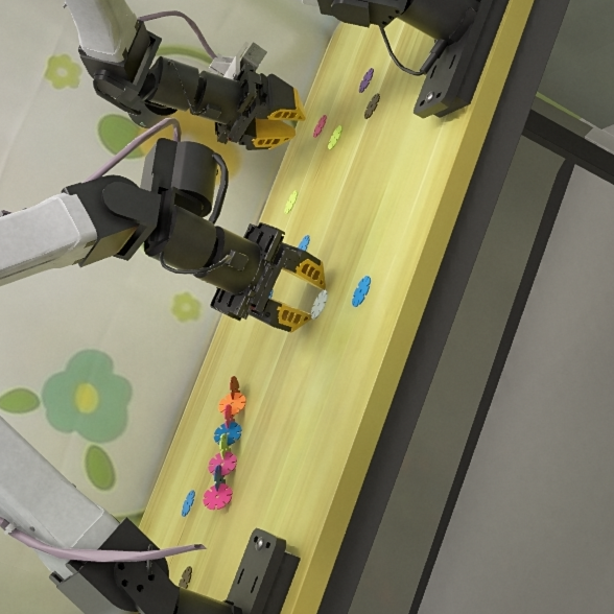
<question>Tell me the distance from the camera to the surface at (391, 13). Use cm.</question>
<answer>105 centimeters from the camera.</answer>
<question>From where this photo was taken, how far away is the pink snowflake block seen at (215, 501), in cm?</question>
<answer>Close to 120 centimeters.</answer>
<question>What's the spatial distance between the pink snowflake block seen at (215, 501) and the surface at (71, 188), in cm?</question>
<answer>Around 37 centimeters.</answer>
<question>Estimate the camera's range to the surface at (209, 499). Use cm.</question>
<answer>Estimated at 121 centimeters.</answer>
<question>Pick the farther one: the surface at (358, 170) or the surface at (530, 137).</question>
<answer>The surface at (530, 137), by depth.</answer>
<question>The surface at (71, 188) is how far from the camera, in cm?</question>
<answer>It's about 105 centimeters away.</answer>
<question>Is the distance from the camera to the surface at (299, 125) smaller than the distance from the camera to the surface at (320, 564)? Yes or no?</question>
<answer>no</answer>
